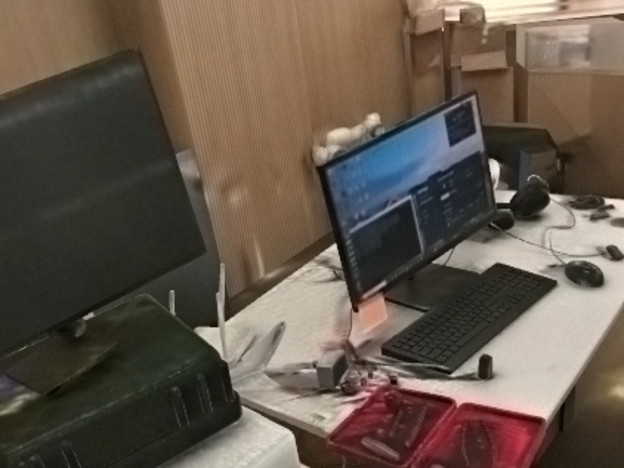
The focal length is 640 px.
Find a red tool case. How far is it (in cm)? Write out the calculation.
Position in the image: (451, 453)
Edges: (356, 408), (529, 466)
Apparent span = √((529 - 356)² + (466 - 408)²) = 182 px
Actual span ≈ 31.3 cm
Distance = focal length × actual span / apparent span = 640 × 31.3 / 182 = 110.1 cm
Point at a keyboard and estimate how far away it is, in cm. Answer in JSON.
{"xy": [491, 308], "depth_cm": 138.5}
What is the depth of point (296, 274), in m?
1.748
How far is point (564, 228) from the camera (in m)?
1.677
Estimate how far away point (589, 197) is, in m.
1.777
